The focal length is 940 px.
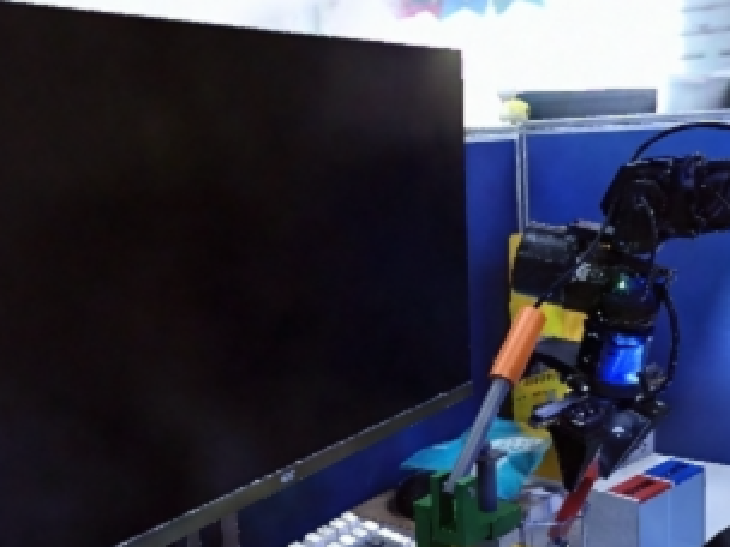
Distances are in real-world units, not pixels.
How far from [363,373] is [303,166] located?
0.654 feet

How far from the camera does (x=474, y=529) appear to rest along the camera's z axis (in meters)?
0.618

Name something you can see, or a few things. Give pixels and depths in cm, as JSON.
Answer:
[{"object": "black computer monitor", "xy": [152, 308], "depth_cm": 64.4}]

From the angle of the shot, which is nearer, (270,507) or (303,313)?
(303,313)

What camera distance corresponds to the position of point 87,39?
23.40 inches

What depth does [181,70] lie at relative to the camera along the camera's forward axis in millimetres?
657

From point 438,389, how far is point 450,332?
0.201ft

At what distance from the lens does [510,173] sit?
51.35 inches

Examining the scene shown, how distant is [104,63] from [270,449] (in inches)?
12.61

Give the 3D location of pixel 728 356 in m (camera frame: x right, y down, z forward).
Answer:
(0.463, 0.105, 1.174)

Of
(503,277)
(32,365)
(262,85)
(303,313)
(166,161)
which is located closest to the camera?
(32,365)

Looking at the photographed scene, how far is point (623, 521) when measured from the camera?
870 mm

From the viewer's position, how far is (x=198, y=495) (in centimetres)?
68.5

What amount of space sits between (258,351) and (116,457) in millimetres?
148

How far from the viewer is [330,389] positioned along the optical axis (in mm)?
806

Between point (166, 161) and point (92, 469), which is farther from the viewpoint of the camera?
point (166, 161)

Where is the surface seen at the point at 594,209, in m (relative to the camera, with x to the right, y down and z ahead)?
(0.310, -0.086, 1.260)

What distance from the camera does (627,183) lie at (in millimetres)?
693
